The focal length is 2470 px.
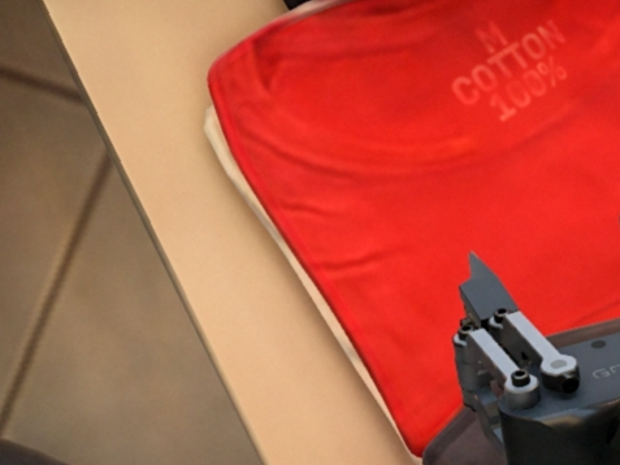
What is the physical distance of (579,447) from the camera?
2.256ft

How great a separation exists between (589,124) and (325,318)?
0.14m

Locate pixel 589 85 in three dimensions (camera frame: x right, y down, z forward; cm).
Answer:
(11.6, -6.1, 102.7)

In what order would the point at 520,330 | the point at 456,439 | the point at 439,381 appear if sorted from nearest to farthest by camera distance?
1. the point at 520,330
2. the point at 456,439
3. the point at 439,381

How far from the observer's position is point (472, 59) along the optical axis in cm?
103.5

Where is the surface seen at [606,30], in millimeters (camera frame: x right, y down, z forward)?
(124, -85, 1034)

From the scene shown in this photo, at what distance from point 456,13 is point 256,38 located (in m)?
0.09

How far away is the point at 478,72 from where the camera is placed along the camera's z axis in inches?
40.69

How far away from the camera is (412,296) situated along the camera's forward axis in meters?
1.00

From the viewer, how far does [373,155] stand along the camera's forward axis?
1.03m

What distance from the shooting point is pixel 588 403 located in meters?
0.69

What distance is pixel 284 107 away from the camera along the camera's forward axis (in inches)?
40.77

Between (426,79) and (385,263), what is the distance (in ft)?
0.27

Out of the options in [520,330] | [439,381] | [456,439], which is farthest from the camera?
[439,381]

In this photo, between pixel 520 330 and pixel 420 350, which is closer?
pixel 520 330

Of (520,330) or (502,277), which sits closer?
(520,330)

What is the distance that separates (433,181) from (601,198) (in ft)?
0.23

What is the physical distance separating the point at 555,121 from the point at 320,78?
100 millimetres

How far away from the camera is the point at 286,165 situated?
1027mm

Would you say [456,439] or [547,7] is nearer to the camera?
[456,439]

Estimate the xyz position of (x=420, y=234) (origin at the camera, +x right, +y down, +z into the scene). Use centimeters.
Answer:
(4.5, 0.1, 101.3)

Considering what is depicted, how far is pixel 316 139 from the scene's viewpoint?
103.0 cm
